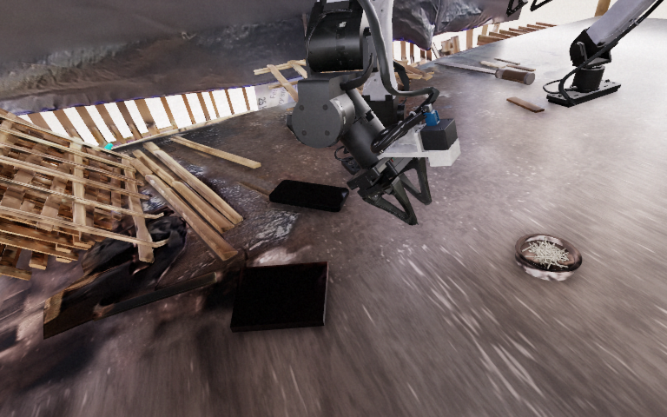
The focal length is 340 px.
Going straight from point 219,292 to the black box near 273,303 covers 98 mm.
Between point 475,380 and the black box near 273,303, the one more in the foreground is point 475,380.
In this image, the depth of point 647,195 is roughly 564 mm.
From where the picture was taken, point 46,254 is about 610 mm away.
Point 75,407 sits 380 mm from the camera.
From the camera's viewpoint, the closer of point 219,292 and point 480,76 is point 219,292.
